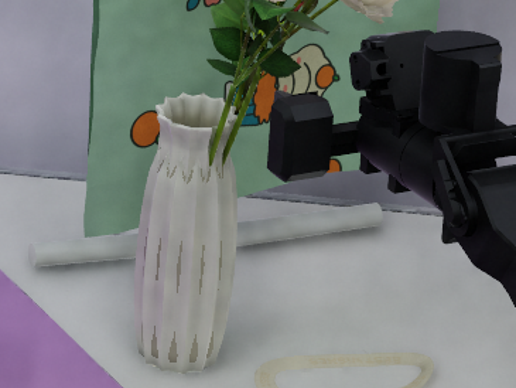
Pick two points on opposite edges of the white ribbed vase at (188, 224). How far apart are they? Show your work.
True span ≈ 24.8 cm
Edges: (176, 372), (199, 94)
Span in pixels = √((199 − 176)² + (372 − 94)²) = 279 px
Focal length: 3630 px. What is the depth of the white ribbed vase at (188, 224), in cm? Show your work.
Depth = focal length × true span ÷ span in pixels = 3630 × 24.8 ÷ 279 = 322.7 cm
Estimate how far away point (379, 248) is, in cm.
344.0
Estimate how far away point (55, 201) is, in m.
3.47
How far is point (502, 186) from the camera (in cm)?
261.3
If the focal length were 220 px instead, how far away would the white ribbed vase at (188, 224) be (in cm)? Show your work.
Depth = focal length × true span ÷ span in pixels = 220 × 24.8 ÷ 279 = 19.6 cm
